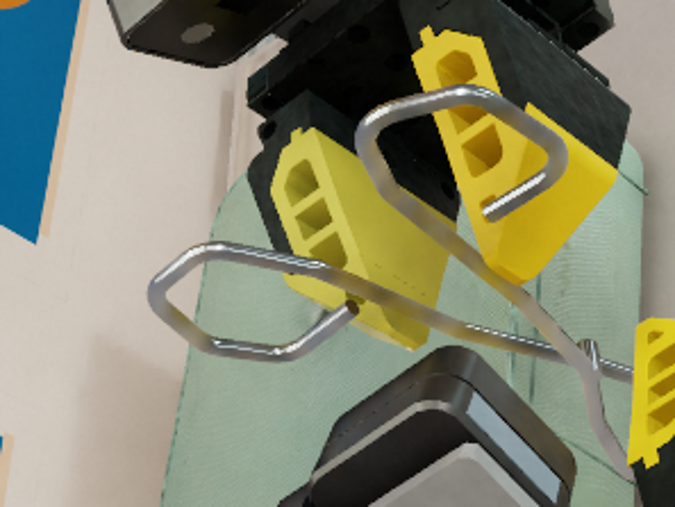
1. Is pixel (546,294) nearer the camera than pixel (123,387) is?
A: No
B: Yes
B
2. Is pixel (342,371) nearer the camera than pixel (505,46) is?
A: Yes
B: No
B
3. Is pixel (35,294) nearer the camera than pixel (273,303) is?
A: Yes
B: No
B
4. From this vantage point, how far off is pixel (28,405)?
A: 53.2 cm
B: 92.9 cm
B
